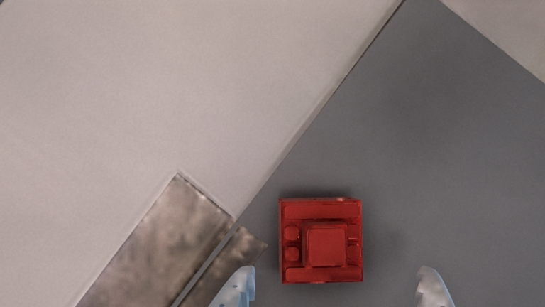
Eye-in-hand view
Prompt: How much more remote from the camera is the surface at 380,276 than the red toy brick at pixel 323,250?
Response: 3.2 cm

Prompt: Are the camera and the surface at 88,117 separated by more than 30 cm?
Response: No

Prompt: What's the camera's distance to the surface at 32,99?
Response: 19.3 cm

Prompt: depth of the surface at 504,226
Response: 19.8 cm

